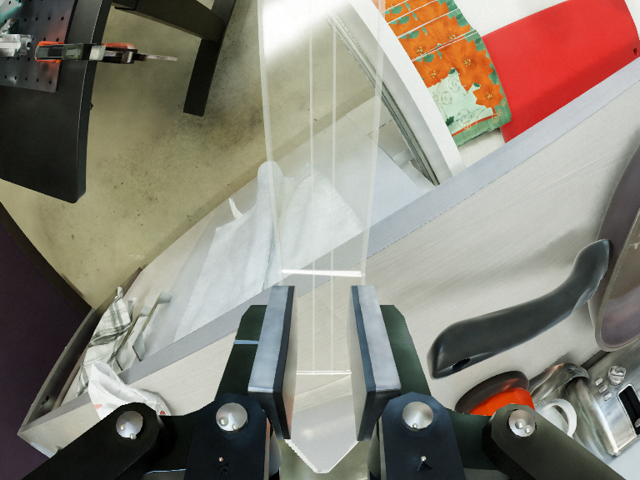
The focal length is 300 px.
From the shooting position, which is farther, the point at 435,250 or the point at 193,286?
the point at 193,286

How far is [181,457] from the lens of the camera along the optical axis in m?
0.039

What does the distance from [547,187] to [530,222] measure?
0.106ft

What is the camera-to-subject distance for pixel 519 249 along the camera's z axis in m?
0.221

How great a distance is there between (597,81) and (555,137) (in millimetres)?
321

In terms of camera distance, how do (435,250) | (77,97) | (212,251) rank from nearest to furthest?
(435,250) < (77,97) < (212,251)

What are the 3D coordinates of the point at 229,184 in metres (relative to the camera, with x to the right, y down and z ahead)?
(-0.355, -0.218, 1.141)

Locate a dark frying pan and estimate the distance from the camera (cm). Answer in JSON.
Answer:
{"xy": [482, 337], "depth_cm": 14.5}

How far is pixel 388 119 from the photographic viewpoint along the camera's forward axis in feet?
1.916

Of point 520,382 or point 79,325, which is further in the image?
point 79,325

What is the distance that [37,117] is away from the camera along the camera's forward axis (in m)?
0.239

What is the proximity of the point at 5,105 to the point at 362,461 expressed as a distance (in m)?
0.909

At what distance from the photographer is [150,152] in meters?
1.053

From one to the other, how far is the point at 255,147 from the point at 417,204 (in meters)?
0.955

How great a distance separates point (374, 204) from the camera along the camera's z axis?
34.7 cm

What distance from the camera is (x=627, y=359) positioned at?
27.5cm

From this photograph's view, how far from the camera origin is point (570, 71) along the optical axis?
28.1cm

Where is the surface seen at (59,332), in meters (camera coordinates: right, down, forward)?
(-1.427, 0.509, 1.172)
